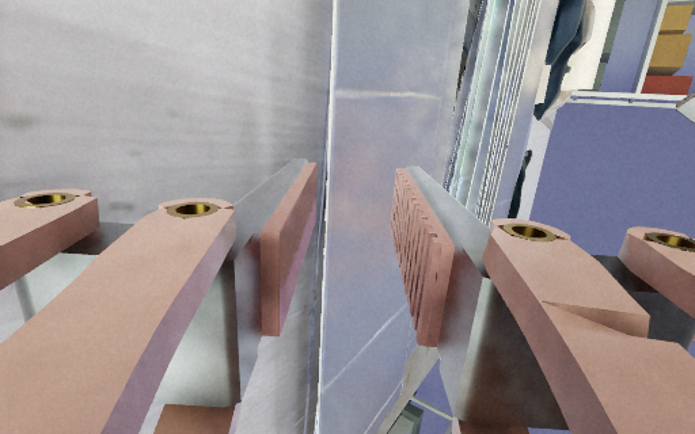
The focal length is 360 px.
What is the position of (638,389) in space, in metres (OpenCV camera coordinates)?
(0.017, 0.010, 0.021)

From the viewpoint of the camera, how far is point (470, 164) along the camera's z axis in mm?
289

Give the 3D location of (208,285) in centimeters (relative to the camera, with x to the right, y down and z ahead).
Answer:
(-1.4, 0.7, 3.5)

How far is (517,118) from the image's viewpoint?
0.921ft

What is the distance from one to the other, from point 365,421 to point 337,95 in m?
0.17

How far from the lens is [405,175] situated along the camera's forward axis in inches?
3.83

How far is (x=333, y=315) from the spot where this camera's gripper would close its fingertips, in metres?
0.05

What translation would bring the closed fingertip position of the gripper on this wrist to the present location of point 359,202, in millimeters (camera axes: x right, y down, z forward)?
(2, 1, 26)

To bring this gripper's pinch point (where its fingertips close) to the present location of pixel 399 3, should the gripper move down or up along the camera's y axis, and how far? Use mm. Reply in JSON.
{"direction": "up", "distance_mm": 70}

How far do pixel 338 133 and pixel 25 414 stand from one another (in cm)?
10.4

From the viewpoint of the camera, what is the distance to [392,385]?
22.6cm

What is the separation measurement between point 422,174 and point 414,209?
0.03 metres

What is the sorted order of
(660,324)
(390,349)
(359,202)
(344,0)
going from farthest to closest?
(390,349) > (359,202) > (344,0) > (660,324)

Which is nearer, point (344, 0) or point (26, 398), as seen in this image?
point (26, 398)

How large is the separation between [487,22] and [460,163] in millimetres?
95

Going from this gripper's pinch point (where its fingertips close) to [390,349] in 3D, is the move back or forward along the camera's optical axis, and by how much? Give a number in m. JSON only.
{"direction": "forward", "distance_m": 0.096}

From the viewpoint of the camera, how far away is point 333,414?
0.522 feet

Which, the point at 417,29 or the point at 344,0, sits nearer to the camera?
the point at 344,0

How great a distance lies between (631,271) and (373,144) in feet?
0.33

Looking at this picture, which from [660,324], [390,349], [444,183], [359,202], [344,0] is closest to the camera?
[660,324]

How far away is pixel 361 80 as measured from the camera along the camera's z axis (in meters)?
0.12

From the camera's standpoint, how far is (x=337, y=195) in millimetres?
121

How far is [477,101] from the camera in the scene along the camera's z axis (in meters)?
0.26

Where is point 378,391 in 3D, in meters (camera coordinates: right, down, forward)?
(0.017, 0.099, 0.204)

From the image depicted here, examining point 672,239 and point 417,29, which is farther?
point 417,29

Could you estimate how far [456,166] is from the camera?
0.26 m

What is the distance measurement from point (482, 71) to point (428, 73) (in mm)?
115
